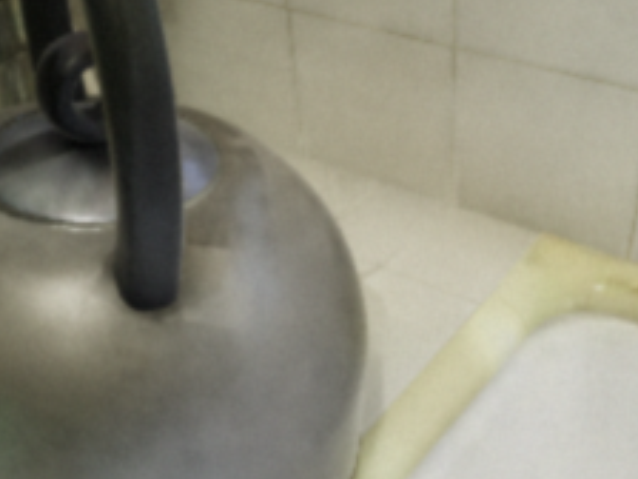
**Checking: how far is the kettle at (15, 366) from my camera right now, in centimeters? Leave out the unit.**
24.2

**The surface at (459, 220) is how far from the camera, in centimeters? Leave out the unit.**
49.4

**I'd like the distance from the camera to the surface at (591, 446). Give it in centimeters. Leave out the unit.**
46.0

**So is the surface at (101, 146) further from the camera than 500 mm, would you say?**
no

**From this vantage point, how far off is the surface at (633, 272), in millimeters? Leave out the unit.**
442

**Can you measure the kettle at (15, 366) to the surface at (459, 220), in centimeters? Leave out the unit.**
30.4

